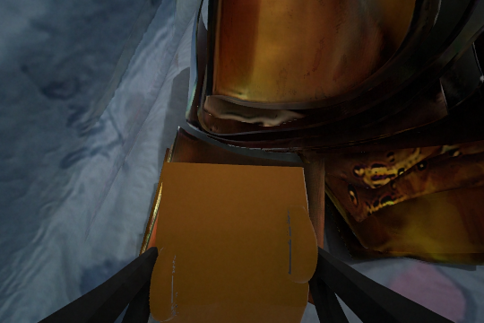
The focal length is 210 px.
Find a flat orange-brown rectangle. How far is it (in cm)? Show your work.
Position in the image: (237, 240)
Edge pixels: (155, 241), (317, 248)
Apparent size = √((317 - 155)² + (248 - 241)²) = 162 px
True size ≈ 7.6 cm
Distance = focal length · true size / apparent size = 210 · 7.6 / 162 = 9.9 cm
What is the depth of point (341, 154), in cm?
19.3
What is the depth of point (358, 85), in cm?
12.5
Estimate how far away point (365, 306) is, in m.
0.062
